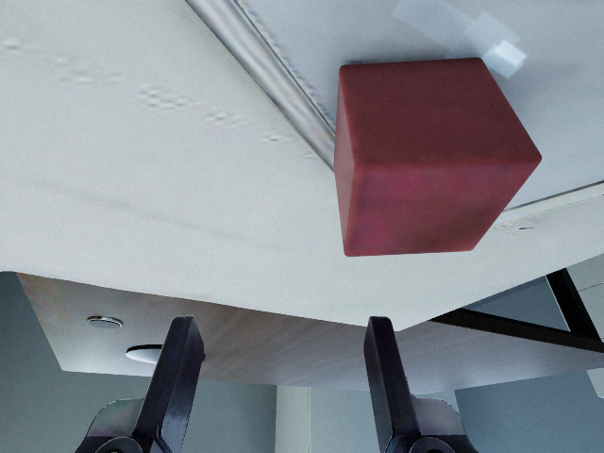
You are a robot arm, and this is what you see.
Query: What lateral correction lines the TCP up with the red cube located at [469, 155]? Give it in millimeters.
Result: right by 51
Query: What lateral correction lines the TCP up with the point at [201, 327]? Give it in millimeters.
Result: left by 151
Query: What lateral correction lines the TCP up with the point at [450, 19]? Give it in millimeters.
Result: right by 54
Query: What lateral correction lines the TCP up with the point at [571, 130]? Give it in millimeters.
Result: right by 123
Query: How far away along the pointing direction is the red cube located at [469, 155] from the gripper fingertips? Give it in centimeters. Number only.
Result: 0.5
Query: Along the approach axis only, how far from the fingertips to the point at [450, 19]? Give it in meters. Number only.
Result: 0.048
